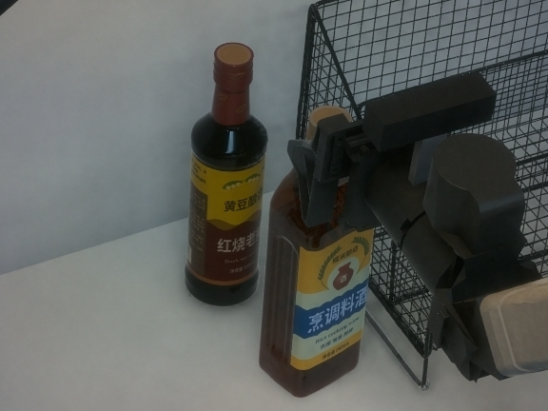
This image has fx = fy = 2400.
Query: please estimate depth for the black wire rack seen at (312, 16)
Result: 1.96 metres
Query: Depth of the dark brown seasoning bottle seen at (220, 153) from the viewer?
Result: 1.92 metres
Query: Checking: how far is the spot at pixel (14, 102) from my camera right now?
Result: 1.93 metres
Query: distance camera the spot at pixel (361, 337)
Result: 1.95 metres
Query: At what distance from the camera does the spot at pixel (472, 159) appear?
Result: 1.62 metres
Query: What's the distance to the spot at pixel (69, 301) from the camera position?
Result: 2.02 metres
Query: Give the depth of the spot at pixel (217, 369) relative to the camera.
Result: 1.97 metres
